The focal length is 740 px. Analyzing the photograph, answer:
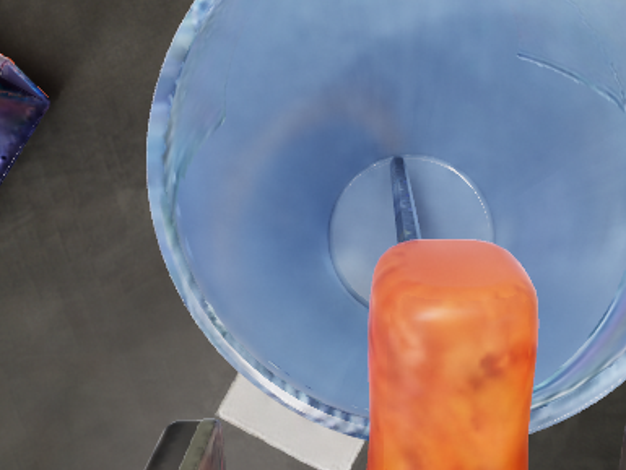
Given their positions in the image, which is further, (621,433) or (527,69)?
(621,433)

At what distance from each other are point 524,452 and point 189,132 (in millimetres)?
76

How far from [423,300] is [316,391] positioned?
49 mm

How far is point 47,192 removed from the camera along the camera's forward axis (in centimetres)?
26.3

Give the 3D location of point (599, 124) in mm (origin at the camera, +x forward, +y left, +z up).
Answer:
(147, -59, 23)

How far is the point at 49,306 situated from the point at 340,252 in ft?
0.33

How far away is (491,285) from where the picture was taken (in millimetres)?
73

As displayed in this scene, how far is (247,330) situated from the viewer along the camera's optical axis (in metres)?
0.12

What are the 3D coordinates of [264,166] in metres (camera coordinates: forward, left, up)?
(0.168, 0.011, 0.015)

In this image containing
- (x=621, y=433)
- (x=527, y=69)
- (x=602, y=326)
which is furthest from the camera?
(x=621, y=433)

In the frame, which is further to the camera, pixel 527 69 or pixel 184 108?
pixel 527 69

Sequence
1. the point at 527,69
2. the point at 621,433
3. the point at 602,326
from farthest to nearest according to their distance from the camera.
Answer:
the point at 621,433
the point at 527,69
the point at 602,326

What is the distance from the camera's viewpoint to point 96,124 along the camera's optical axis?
264 mm

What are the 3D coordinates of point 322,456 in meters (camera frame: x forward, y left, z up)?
(0.242, -0.004, -0.072)

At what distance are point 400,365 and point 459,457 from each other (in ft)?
0.04

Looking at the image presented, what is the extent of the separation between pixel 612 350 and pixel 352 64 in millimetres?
91

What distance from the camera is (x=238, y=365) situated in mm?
113

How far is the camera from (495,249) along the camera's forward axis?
8.2cm

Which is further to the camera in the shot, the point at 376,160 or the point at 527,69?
the point at 376,160

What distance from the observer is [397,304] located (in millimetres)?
73

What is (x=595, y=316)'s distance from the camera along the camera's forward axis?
12.9 centimetres

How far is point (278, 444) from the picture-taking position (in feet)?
0.80

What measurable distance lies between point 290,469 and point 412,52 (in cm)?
14.1
